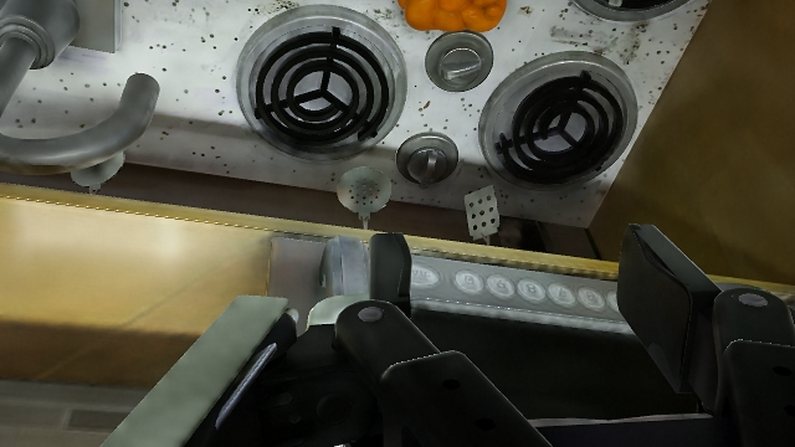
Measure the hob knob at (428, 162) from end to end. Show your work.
Real size ≈ 3.6 cm
Edges: (413, 178), (442, 149)
Size in the image = √((442 − 413)² + (178 − 149)²) = 41 px
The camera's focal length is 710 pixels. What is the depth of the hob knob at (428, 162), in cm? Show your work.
Depth = focal length × real size / size in the image = 710 × 3.6 / 41 = 62.3 cm
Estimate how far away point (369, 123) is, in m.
0.58
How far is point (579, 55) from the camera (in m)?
0.56
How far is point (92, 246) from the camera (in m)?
0.34
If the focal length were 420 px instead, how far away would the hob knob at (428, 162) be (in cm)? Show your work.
Depth = focal length × real size / size in the image = 420 × 3.6 / 41 = 36.9 cm
